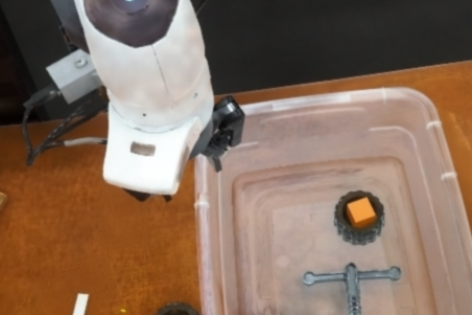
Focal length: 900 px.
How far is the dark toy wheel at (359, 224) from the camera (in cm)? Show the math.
True size ≈ 6.4 cm
Edges: (359, 190), (359, 244)
Apparent size = 244 - 190 = 54 px
Distance = focal length × true size / apparent size = 900 × 6.4 / 54 = 106.7 cm
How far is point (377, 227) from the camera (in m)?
1.047
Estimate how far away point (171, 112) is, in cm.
73.3
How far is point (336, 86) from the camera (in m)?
1.240
